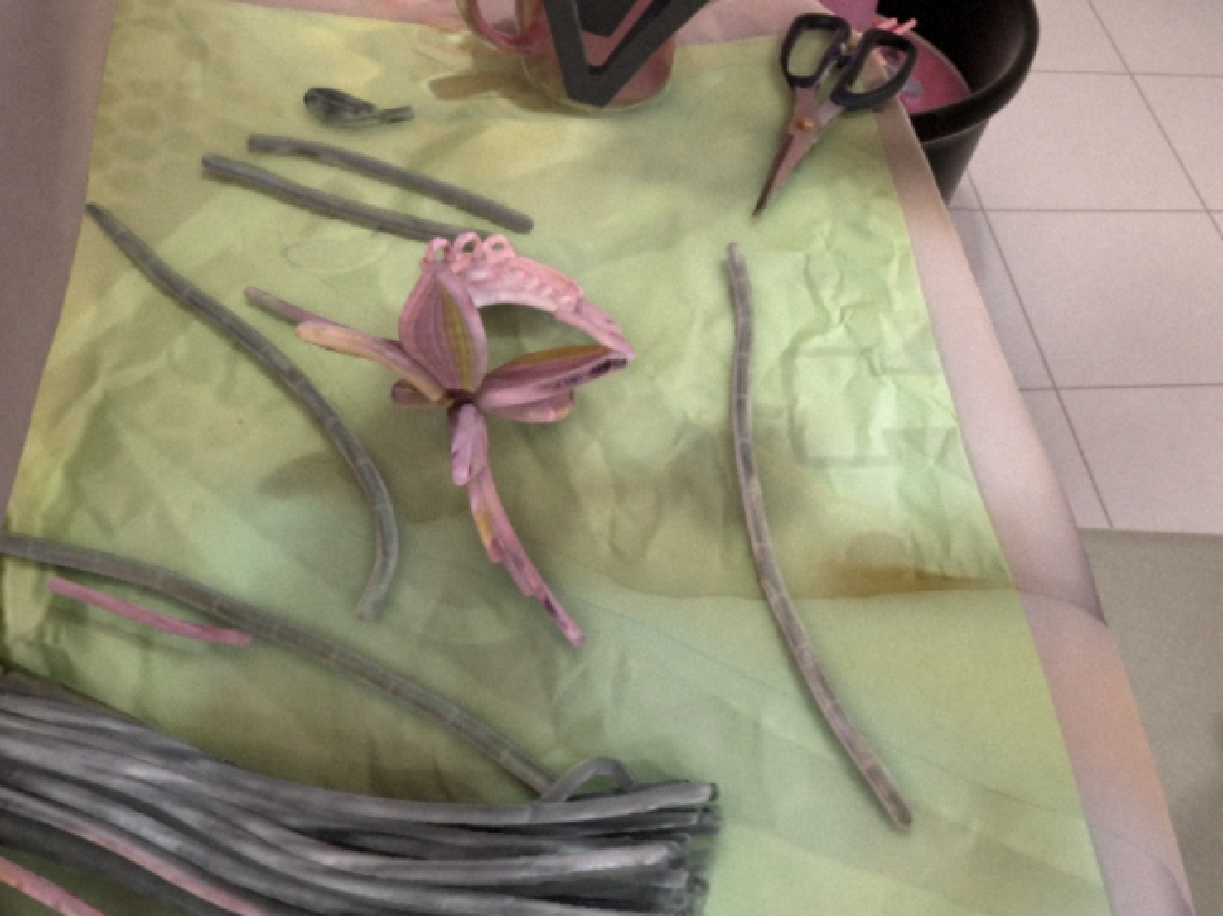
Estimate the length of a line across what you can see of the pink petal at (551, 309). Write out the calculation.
Physical size ≈ 10.2 cm
Opposite edges: (435, 238), (633, 359)
Apparent size = sqrt((633 - 435)^2 + (359 - 238)^2) = 232 px
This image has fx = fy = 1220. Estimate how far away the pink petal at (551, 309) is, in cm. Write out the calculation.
Distance from the camera = focal length * physical size / apparent size = 1220 * 10.2 / 232 = 53.6 cm
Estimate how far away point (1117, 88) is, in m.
1.66
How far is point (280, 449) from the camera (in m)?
0.51
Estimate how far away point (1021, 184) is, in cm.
150.1
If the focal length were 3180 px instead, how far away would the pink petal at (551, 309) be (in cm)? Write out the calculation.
Distance from the camera = focal length * physical size / apparent size = 3180 * 10.2 / 232 = 139.8 cm
